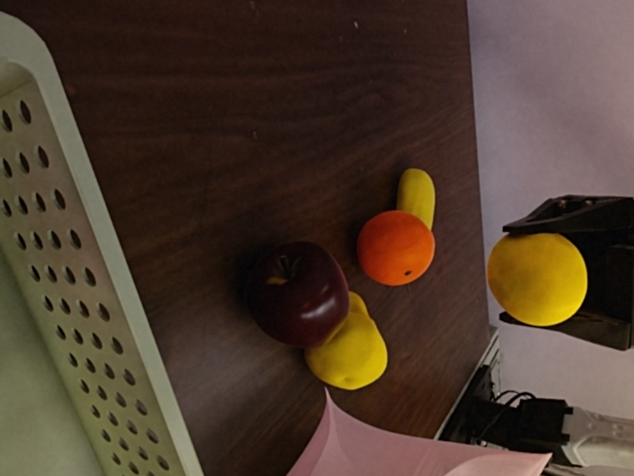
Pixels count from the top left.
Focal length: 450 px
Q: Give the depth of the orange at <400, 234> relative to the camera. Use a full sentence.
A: Measured from the camera, the orange at <400, 234> is 15.6 in away.
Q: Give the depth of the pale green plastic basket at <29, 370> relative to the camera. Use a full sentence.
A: Measured from the camera, the pale green plastic basket at <29, 370> is 8.4 in away.
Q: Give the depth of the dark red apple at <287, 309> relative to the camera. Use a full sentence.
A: Measured from the camera, the dark red apple at <287, 309> is 11.2 in away.
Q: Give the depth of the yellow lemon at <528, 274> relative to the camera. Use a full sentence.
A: Measured from the camera, the yellow lemon at <528, 274> is 11.2 in away.
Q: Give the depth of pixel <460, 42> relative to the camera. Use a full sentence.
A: Measured from the camera, pixel <460, 42> is 25.3 in away.
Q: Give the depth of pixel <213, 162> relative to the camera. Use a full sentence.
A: Measured from the camera, pixel <213, 162> is 11.7 in away.
